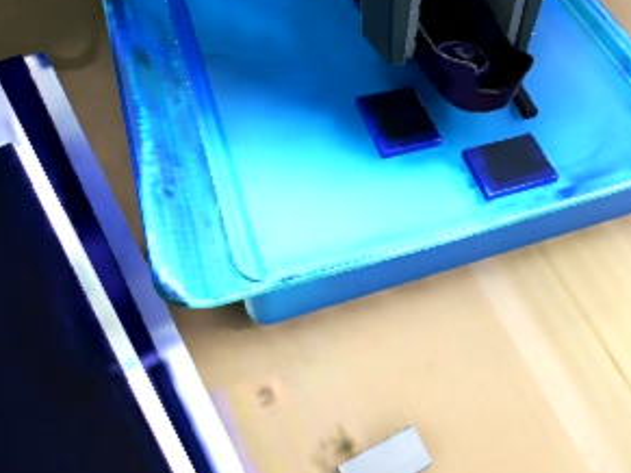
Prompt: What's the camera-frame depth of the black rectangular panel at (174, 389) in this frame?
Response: 155 millimeters

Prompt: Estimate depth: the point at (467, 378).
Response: 156 millimeters

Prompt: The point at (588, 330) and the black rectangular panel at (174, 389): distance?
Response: 109 millimeters

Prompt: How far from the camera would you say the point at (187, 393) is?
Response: 156 millimeters

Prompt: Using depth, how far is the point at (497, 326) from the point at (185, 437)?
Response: 82 millimeters

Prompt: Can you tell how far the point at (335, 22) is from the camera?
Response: 190 millimeters

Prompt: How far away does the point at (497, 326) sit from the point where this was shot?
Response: 162 millimeters

